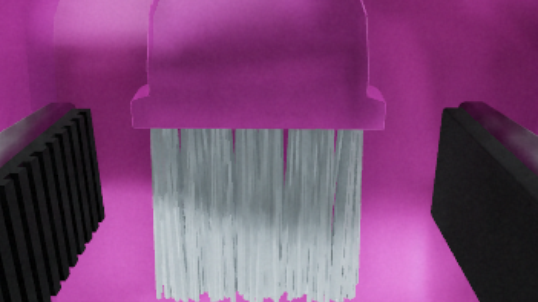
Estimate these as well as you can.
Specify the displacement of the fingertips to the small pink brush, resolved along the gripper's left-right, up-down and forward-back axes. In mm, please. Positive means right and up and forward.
-10, 12, 12
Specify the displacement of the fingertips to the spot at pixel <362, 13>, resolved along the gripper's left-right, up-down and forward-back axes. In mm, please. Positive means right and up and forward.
18, 23, 12
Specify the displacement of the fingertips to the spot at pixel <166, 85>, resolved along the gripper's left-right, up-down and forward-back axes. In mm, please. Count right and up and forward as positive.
-20, 10, 13
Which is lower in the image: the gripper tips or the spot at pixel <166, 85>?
the gripper tips
